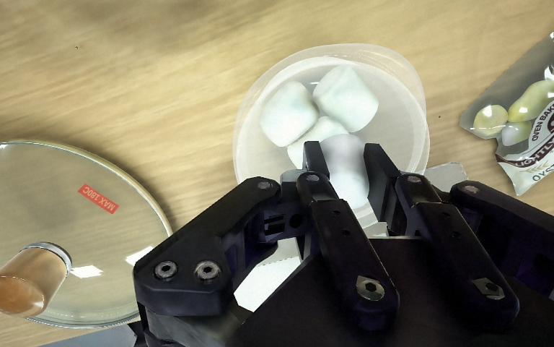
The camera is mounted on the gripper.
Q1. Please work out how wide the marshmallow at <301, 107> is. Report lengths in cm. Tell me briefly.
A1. 3.4 centimeters, roughly.

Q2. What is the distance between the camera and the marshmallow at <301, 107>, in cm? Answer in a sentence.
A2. It's 18.4 centimeters away.

